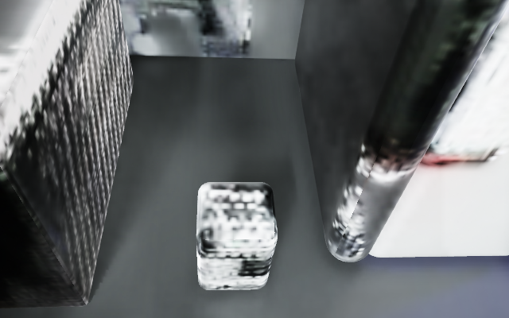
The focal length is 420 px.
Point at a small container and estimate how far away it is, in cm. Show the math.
Position in the image: (224, 233)
Edges: (196, 236), (277, 236)
Size in pixels = 277 − 196 = 81 px
Real size ≈ 3.6 cm
Depth = focal length × real size ÷ size in pixels = 420 × 3.6 ÷ 81 = 18.7 cm
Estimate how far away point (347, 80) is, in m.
0.194
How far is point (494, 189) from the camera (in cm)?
18.8
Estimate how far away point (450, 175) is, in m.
0.178
